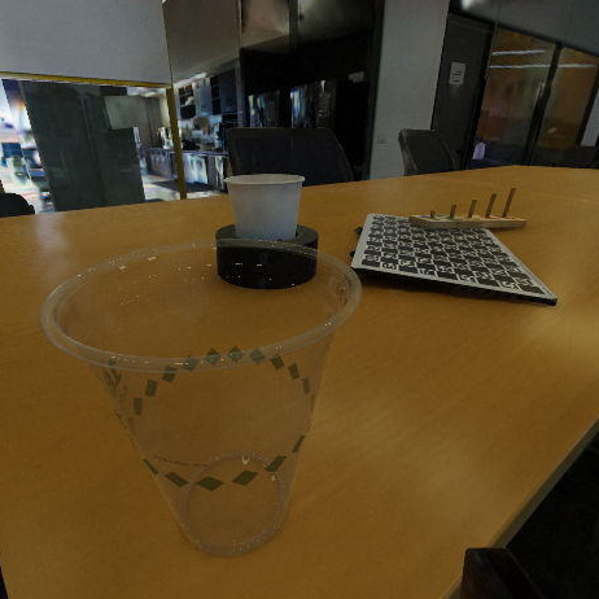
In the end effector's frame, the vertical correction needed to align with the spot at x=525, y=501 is 57 mm down.
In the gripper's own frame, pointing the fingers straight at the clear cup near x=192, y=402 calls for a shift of 12 mm left and 24 mm up.
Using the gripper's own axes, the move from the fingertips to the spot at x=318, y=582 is 23 mm right, 64 mm down and 40 mm forward.
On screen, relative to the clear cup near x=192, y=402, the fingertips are lower.
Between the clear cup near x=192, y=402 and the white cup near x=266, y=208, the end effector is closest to the clear cup.
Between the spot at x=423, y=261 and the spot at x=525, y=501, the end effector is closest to the spot at x=525, y=501.
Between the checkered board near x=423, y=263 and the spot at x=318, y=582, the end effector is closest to the spot at x=318, y=582.
